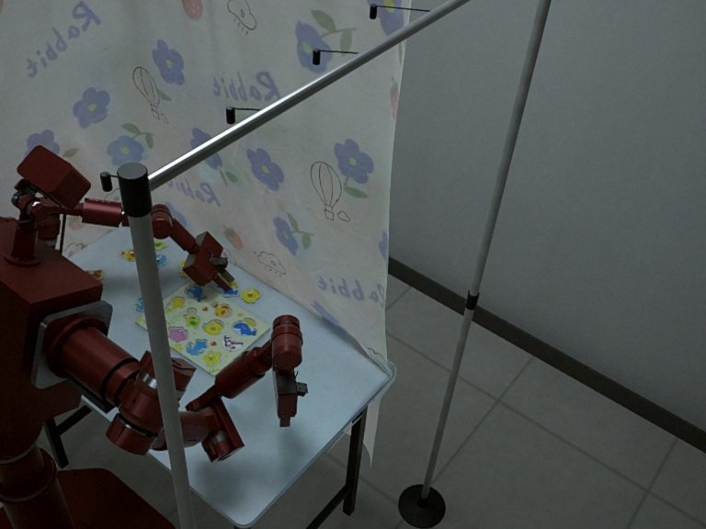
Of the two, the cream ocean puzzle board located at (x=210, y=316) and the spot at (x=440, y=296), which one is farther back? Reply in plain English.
Probably the spot at (x=440, y=296).
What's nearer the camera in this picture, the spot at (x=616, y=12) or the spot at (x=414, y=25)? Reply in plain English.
The spot at (x=414, y=25) is the nearer one.
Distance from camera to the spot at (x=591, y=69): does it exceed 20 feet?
No
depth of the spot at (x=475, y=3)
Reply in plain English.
8.1 feet.
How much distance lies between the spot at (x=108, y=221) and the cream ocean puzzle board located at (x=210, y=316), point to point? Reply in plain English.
The distance is about 1.3 feet.
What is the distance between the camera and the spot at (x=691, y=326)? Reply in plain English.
Around 8.6 feet.
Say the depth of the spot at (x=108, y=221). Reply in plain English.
The camera is 6.6 feet from the spot at (x=108, y=221).
